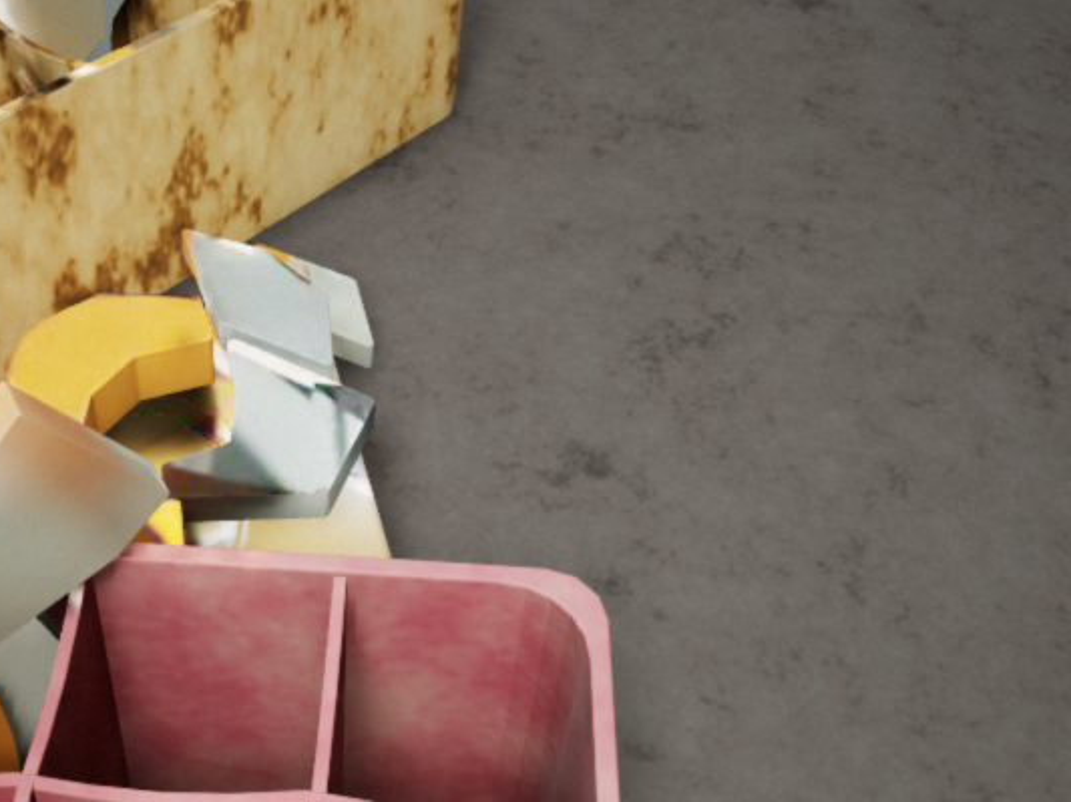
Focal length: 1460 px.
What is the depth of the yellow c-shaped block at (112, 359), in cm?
52.1
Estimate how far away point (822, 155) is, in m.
0.721
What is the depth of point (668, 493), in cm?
56.0
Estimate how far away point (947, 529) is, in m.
0.555
